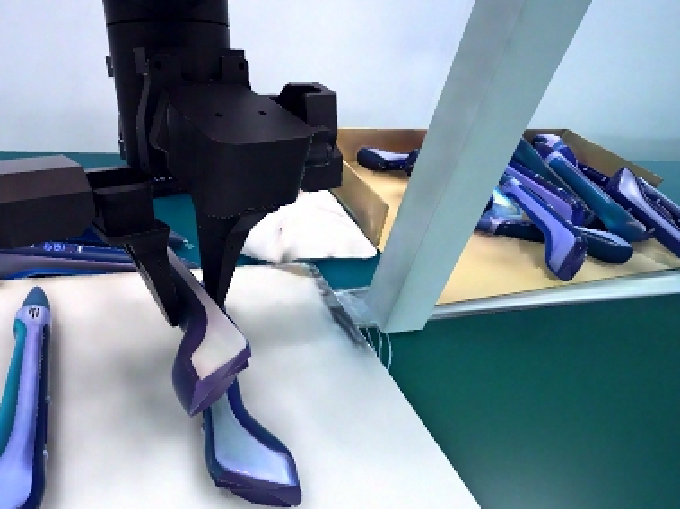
**Question:** For this image, determine the depth of the spot at pixel 670,314.
**Answer:** In camera coordinates, the spot at pixel 670,314 has a depth of 51.6 cm.

**Question:** Of the two, the grey post at 526,15 and the pen at 219,361, which is closest to the camera?
**Answer:** Between the pen at 219,361 and the grey post at 526,15, the nearer to the camera turns out to be the pen.

**Question:** Check whether the distance from the camera to the spot at pixel 117,404 is below 12 cm. Answer yes or no.
**Answer:** No

**Question:** what is distance of the spot at pixel 497,441 to the camera
**Answer:** The spot at pixel 497,441 sits 32.0 cm from the camera.

